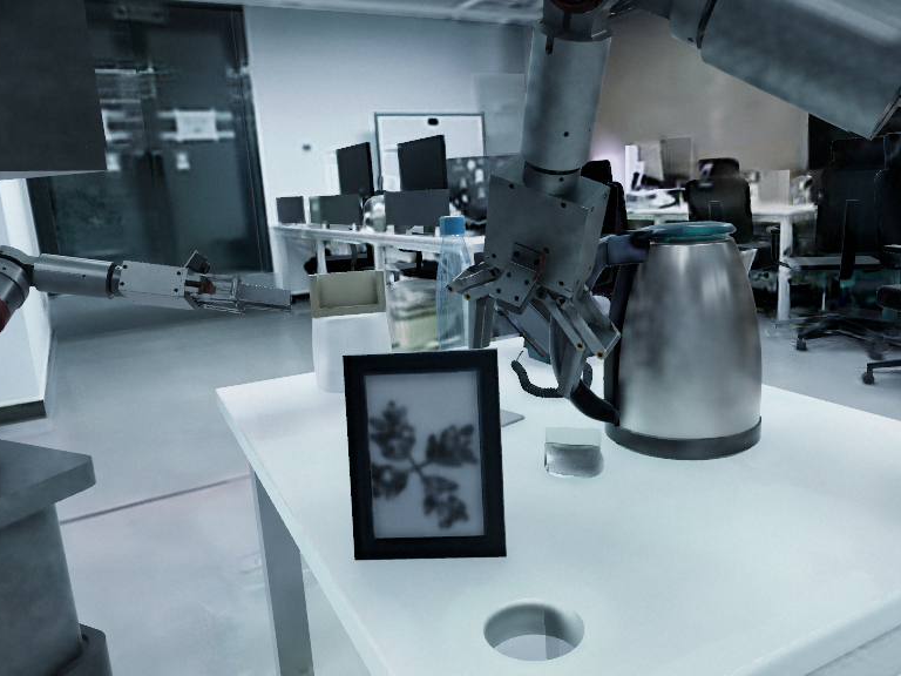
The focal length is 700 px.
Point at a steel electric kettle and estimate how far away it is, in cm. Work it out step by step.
Location: (704, 357)
Endpoints: (665, 224), (665, 458)
Size in pixels = 458 - 224 = 234 px
True size ≈ 22.1 cm
Distance from the camera = focal length × true size / size in pixels = 700 × 22.1 / 234 = 66.1 cm
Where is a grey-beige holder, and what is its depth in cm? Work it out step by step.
Location: (340, 302)
Endpoints: (309, 296), (384, 290)
Size in pixels = √((384 - 309)² + (296 - 290)²) = 75 px
True size ≈ 10.2 cm
Distance from the camera = focal length × true size / size in pixels = 700 × 10.2 / 75 = 95.2 cm
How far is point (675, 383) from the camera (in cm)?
64.7
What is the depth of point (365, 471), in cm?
50.9
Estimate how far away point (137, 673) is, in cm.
158.7
